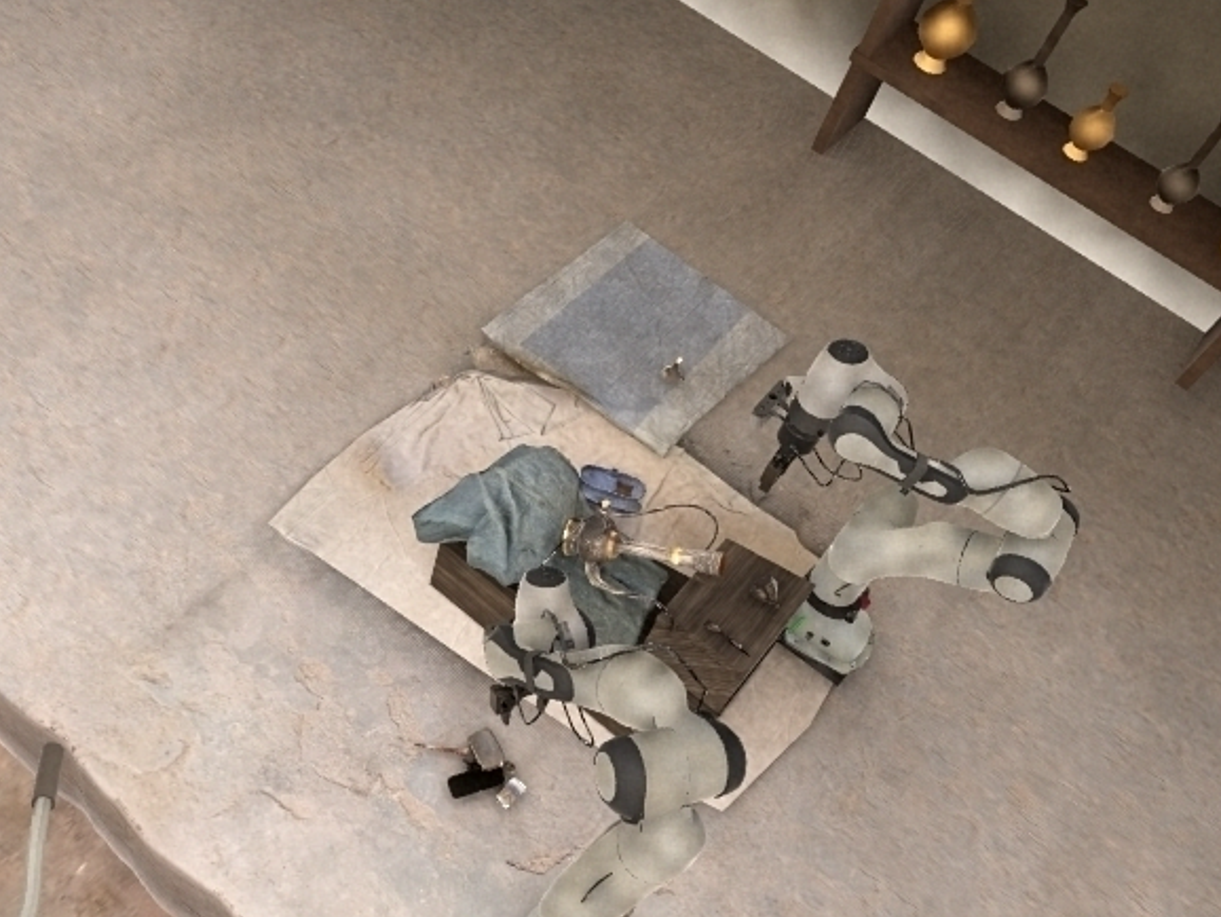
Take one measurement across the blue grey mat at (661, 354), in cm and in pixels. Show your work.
Physical size ~ 54.7 cm
Opposite edges: (552, 276), (722, 399)
Size in pixels = sqrt((722 - 552)**2 + (399 - 276)**2) = 210 px
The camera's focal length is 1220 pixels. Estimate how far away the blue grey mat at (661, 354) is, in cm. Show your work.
Depth = focal length * physical size / size in pixels = 1220 * 54.7 / 210 = 317.8 cm
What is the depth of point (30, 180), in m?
2.976
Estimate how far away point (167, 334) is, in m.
2.809
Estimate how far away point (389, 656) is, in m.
2.486
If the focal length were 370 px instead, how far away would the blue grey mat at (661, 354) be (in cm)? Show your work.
Depth = focal length * physical size / size in pixels = 370 * 54.7 / 210 = 96.4 cm
